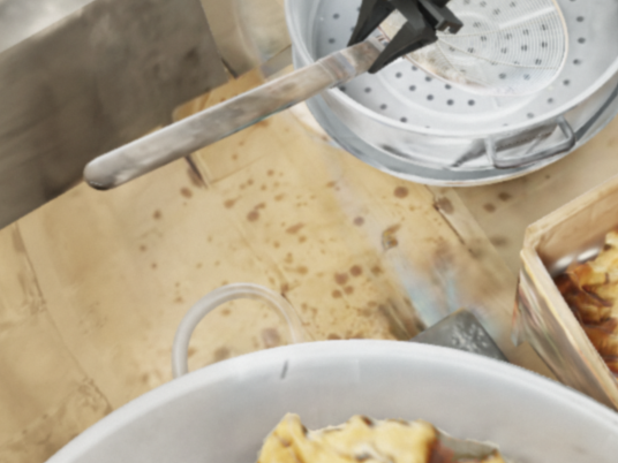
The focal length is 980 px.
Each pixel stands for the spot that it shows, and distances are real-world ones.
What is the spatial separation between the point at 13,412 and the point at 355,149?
544 millimetres

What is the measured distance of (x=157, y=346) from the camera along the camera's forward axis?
4.048 ft

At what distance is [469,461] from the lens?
0.68 m

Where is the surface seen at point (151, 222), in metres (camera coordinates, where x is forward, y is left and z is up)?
(1.312, 0.210, 0.011)

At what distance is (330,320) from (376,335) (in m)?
0.06

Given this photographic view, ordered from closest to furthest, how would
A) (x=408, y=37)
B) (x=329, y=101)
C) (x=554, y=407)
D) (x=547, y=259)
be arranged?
(x=554, y=407) → (x=547, y=259) → (x=408, y=37) → (x=329, y=101)

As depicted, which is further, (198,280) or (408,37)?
(198,280)

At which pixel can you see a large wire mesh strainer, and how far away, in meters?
(322, 76), 1.021 meters

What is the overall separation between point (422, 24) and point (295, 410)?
1.555 ft

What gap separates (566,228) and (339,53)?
382 millimetres

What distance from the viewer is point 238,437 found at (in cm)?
71.0

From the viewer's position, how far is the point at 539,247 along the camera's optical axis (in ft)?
2.50

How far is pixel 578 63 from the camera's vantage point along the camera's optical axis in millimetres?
1229

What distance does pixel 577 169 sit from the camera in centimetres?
127.5

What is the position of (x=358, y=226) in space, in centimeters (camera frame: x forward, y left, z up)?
(126.9, -6.3, 0.7)

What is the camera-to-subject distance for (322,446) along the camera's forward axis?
2.289ft

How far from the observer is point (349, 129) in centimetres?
124.3

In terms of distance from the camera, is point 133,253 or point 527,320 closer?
point 527,320
